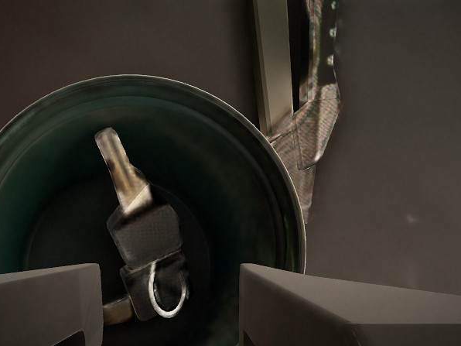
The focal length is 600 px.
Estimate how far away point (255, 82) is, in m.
0.222
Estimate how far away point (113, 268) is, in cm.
19.2
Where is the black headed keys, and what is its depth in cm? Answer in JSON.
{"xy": [136, 217], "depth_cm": 16.7}
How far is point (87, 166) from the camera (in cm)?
18.5
